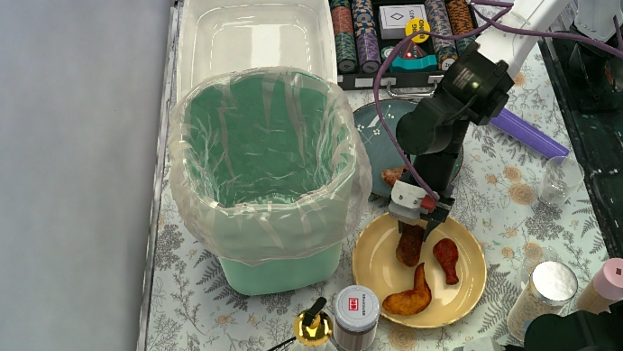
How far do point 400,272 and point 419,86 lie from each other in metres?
0.39

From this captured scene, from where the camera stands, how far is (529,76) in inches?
49.13

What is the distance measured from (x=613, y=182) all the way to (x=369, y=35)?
50.3cm

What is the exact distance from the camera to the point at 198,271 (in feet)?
3.34

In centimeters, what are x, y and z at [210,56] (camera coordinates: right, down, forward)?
(-19.4, -22.9, 127.8)

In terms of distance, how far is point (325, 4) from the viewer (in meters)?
1.24

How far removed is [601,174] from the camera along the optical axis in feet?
3.67

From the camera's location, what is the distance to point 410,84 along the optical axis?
1.22 metres

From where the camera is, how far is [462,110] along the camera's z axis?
0.85 meters

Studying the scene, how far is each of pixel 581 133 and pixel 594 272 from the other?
276 millimetres

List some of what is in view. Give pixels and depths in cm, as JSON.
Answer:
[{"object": "clear cup", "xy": [554, 189], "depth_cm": 103.4}, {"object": "orange chicken wing", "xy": [403, 307], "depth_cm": 95.5}, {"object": "purple cylinder", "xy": [517, 129], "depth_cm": 113.7}]

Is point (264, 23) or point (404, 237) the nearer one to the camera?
point (404, 237)

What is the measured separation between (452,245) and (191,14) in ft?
2.15

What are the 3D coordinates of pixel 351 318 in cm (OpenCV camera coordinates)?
(5.2, 18.8, 87.1)

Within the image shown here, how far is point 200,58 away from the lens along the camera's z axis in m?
1.26

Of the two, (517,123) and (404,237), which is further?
(517,123)

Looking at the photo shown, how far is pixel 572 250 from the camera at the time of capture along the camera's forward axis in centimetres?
103.4

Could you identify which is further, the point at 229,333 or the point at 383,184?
the point at 383,184
